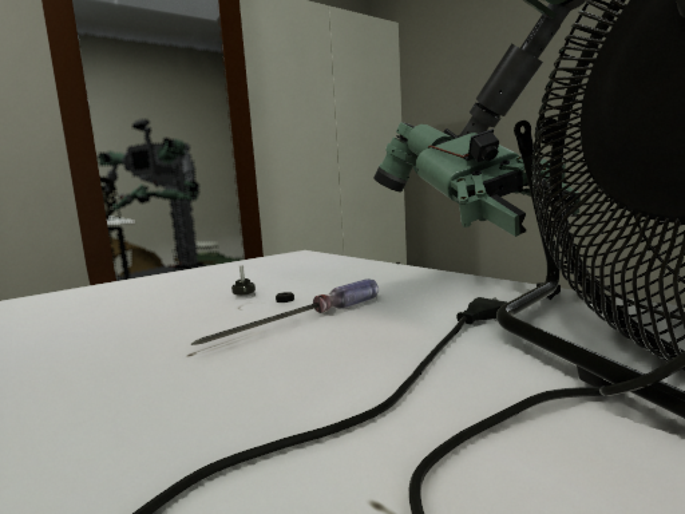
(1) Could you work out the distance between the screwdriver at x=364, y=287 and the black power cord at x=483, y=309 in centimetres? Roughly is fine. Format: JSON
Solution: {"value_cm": 12}
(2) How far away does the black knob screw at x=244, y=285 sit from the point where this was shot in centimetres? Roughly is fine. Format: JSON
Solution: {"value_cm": 47}
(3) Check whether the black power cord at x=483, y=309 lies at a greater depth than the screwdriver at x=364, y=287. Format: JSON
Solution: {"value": false}
